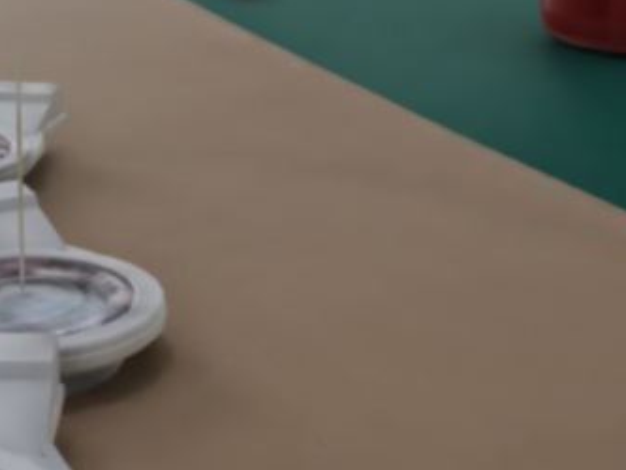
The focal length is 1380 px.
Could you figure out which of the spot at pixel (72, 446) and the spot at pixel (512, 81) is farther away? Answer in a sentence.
That's the spot at pixel (512, 81).
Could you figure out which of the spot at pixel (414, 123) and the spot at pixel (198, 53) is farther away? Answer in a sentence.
That's the spot at pixel (198, 53).
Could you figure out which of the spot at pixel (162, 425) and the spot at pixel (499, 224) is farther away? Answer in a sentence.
That's the spot at pixel (499, 224).
